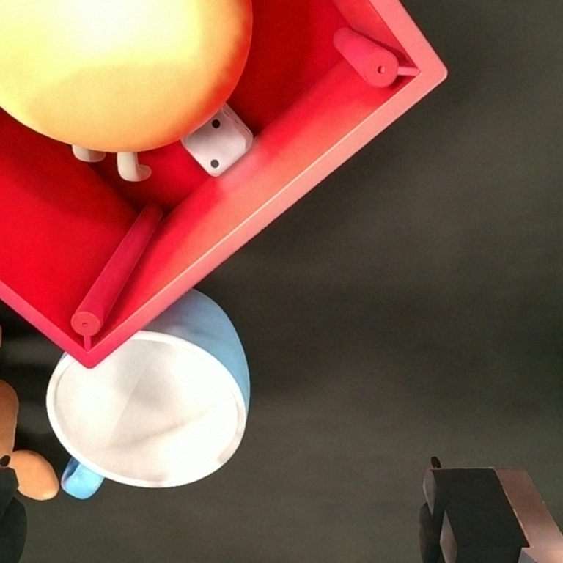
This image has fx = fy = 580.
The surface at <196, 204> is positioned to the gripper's left.
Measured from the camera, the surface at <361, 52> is 0.114 m away.
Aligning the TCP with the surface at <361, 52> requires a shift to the right.
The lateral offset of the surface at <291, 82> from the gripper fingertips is 0.013 m to the right.
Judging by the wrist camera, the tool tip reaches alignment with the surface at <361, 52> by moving up.
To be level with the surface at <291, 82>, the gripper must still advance 0.117 m.
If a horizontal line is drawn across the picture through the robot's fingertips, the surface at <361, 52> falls above it.
